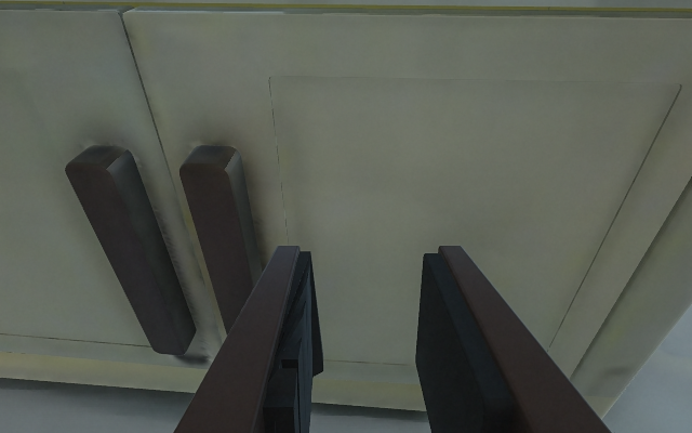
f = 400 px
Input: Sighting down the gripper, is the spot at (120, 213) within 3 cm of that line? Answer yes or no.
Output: No.
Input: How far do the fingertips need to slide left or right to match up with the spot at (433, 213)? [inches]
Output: right: 0.8
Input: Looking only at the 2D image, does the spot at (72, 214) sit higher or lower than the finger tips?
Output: Higher.
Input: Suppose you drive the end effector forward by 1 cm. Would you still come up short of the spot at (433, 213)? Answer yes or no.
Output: Yes.
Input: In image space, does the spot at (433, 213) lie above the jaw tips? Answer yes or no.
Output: Yes.
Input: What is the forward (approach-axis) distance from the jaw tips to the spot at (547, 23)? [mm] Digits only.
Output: 19
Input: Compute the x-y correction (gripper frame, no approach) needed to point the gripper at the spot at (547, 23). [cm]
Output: right: 3.5 and up: 5.2
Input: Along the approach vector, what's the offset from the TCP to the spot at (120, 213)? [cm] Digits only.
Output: 2.9
